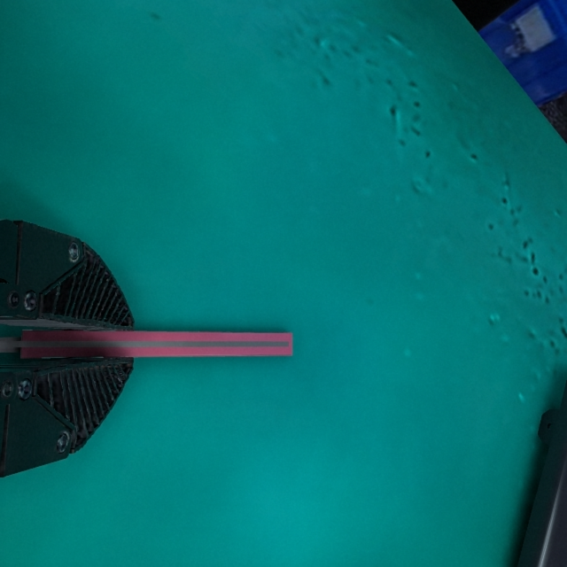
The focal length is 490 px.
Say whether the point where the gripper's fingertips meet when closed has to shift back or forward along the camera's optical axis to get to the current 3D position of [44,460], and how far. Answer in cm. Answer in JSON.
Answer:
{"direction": "back", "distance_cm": 5.9}

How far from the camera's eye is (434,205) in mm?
274

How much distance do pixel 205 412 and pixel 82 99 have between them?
0.465 feet

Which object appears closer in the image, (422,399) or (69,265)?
(69,265)

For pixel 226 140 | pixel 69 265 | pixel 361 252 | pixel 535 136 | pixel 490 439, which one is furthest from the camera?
pixel 535 136

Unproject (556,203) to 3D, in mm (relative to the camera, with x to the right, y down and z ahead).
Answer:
(178, -52, 316)

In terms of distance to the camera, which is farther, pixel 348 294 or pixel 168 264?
pixel 348 294

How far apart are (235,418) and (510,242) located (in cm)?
19.8

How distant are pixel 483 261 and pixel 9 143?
247 millimetres

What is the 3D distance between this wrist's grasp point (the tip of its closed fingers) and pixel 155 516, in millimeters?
73

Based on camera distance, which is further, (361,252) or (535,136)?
(535,136)

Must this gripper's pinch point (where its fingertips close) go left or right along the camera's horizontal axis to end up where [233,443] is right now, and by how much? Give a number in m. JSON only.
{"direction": "right", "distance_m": 0.048}

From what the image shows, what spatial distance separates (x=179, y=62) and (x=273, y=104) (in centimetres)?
4.8

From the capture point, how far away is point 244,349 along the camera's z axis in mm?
213

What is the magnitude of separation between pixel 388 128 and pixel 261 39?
82 mm

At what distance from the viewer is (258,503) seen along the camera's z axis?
0.705 feet

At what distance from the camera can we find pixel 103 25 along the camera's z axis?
21.0 centimetres

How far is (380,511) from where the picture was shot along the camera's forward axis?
0.239 meters

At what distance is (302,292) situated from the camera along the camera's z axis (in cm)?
23.5

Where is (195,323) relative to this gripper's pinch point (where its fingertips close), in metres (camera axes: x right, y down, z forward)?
(0.032, -0.006, 0.022)

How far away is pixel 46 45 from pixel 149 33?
0.044m

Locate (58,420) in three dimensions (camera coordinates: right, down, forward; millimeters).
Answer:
(-64, 39, 137)

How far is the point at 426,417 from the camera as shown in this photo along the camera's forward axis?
0.256 metres

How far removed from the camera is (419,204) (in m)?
0.270

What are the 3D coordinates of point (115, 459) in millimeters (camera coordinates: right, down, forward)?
(-67, 70, 193)

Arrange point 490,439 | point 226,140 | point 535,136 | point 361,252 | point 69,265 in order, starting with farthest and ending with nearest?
point 535,136
point 490,439
point 361,252
point 226,140
point 69,265

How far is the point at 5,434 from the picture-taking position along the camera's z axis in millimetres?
116
